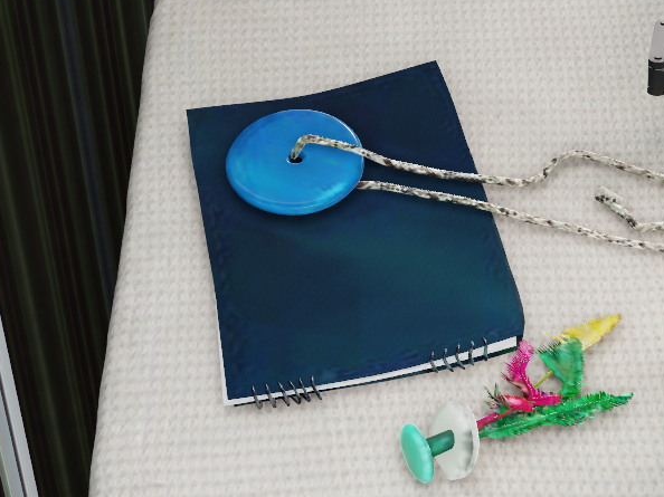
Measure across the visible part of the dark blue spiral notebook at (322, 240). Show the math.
Physical size ~ 20.2 cm
Edges: (210, 263), (481, 209)
Apparent size = sqrt((481 - 210)**2 + (263 - 209)**2) = 276 px
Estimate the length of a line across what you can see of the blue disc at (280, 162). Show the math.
Physical size ~ 10.2 cm
Edges: (225, 162), (364, 162)
Apparent size = 364 - 225 = 139 px
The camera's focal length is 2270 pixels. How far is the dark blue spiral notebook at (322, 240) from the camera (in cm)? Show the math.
Depth = focal length * physical size / apparent size = 2270 * 20.2 / 276 = 166.1 cm
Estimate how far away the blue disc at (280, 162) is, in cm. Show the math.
Depth = focal length * physical size / apparent size = 2270 * 10.2 / 139 = 166.6 cm
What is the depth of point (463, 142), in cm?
169.7
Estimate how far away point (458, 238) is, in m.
1.638
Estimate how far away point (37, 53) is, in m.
2.006
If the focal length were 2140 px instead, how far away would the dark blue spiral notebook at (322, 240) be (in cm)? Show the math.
Depth = focal length * physical size / apparent size = 2140 * 20.2 / 276 = 156.6 cm
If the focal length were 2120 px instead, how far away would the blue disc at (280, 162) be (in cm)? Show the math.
Depth = focal length * physical size / apparent size = 2120 * 10.2 / 139 = 155.6 cm
